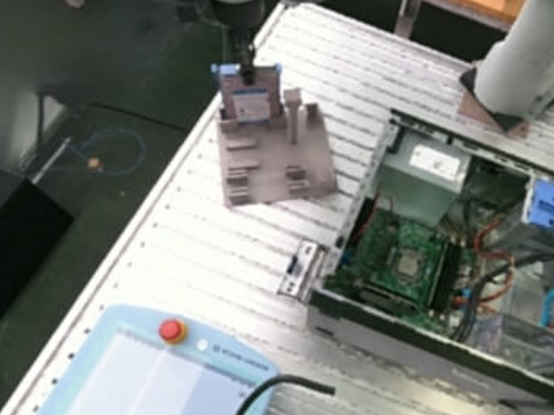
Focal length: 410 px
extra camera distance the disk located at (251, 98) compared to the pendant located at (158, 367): 14.7 cm
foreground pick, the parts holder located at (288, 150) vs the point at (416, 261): The point at (416, 261)
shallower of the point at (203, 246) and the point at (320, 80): The point at (203, 246)
